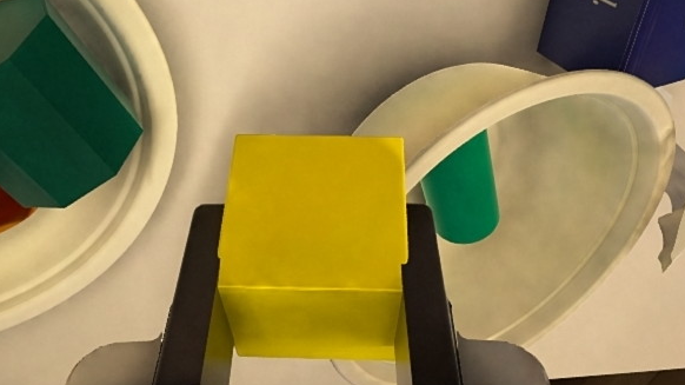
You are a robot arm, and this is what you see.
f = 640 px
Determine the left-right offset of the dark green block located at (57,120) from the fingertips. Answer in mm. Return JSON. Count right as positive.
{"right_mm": -61}
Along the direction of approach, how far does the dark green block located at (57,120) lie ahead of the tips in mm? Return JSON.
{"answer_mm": 41}
